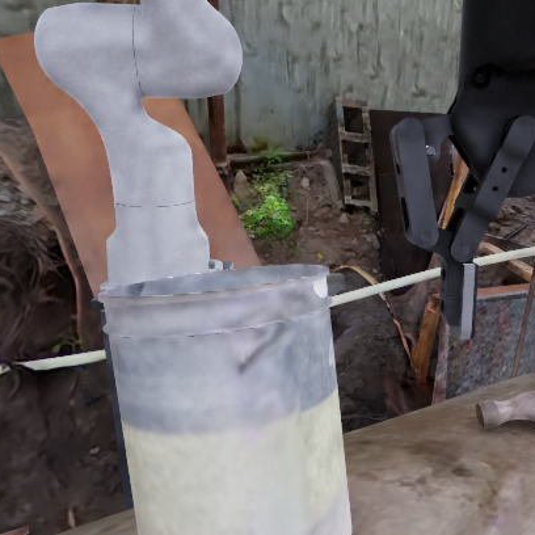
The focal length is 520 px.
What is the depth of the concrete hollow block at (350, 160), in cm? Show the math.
Actual size ≈ 36.5 cm
Opposite edges: (344, 98), (355, 209)
Apparent size = sqrt((355 - 344)^2 + (209 - 98)^2) = 112 px
Depth = focal length * actual size / apparent size = 520 * 36.5 / 112 = 169.5 cm
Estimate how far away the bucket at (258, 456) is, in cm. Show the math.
Actual size ≈ 15.2 cm
Opposite edges: (126, 452), (340, 425)
Apparent size = sqrt((340 - 126)^2 + (452 - 425)^2) = 216 px
Depth = focal length * actual size / apparent size = 520 * 15.2 / 216 = 36.6 cm
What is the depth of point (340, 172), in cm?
167.1
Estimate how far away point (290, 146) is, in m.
1.709
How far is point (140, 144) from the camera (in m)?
0.665
